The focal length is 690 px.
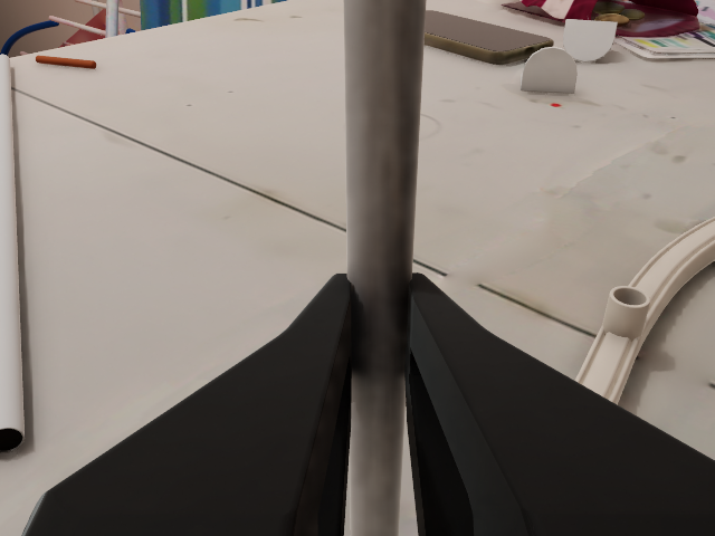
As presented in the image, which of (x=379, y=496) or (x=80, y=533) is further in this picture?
(x=379, y=496)

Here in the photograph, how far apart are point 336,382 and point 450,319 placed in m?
0.019

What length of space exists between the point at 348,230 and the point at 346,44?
2.9cm

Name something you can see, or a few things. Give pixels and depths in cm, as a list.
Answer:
- coloured paper sheet (706, 49): 62.5 cm
- phone (507, 44): 61.8 cm
- small white holder (593, 47): 60.4 cm
- small white clip (555, 78): 53.0 cm
- short orange-brown stick (70, 64): 60.9 cm

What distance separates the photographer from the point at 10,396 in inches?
9.23

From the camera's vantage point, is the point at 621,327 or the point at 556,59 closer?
the point at 621,327

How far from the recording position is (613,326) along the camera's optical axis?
0.832 feet

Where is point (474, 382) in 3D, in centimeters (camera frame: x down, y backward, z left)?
(1.2, -7.0, -1.2)

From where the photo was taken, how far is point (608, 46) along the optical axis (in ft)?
1.969

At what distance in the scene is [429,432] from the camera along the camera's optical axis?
0.349 ft

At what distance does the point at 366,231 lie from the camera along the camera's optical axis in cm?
10.4

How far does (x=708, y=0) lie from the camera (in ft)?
2.690

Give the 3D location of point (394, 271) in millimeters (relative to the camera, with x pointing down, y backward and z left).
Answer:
(1, -108, -6)

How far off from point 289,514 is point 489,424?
2.1 cm

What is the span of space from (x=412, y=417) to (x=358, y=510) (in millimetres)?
44

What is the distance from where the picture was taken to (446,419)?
78mm

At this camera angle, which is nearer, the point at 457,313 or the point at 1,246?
the point at 457,313

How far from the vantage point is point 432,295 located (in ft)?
0.340
